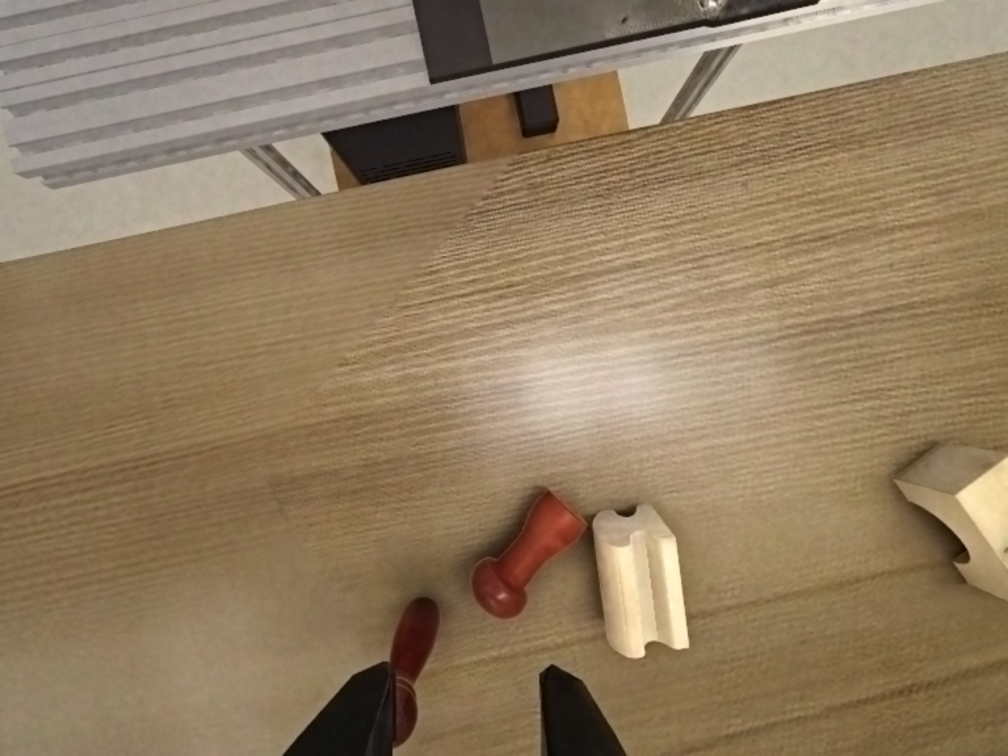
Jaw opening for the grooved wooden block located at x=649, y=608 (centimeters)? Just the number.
3.3
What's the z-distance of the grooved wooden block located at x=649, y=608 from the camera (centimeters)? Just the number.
19.1
